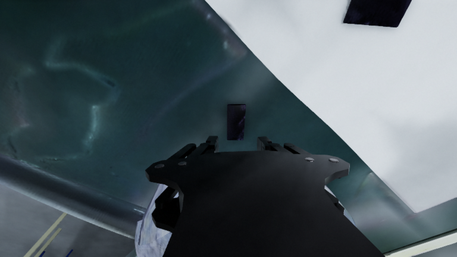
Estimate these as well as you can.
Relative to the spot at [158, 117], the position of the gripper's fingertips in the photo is lower.
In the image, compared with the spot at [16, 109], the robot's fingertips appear lower.
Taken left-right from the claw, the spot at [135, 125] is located 10.3 centimetres to the left.
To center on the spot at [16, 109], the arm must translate left.
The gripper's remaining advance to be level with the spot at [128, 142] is 2.4 centimetres.
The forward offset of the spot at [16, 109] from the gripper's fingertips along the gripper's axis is 0.9 centimetres.
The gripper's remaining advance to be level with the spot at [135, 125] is 1.7 centimetres.
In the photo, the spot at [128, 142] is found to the left of the gripper.
